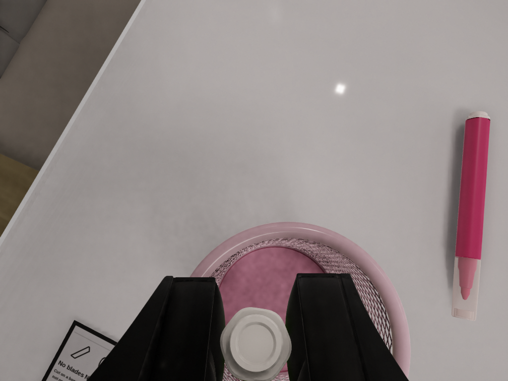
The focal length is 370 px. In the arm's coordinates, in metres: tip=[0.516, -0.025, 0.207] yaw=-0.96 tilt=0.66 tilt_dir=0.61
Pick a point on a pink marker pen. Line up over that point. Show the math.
Pink marker pen: at (475, 140)
Spot straight below the gripper: (255, 275)
Error right in the image ≈ 0.139 m
Error up in the image ≈ 0.083 m
Image right, in the arm's axes = (cos(yaw), sin(yaw)) = (cos(-0.96), sin(-0.96)) = (0.574, -0.819)
Image up, in the arm's axes = (-sin(yaw), cos(yaw)) = (0.819, 0.574)
Move = error right × image right + error up × image up = 0.139 × (0.574, -0.819) + 0.083 × (0.819, 0.574) = (0.148, -0.066) m
Target = tip + move = (0.516, -0.025) + (0.148, -0.066) = (0.664, -0.091) m
Length of the move = √(0.148² + (-0.066)²) = 0.162 m
Lined up already (within 0.02 m)? 0.162 ≥ 0.02, so no
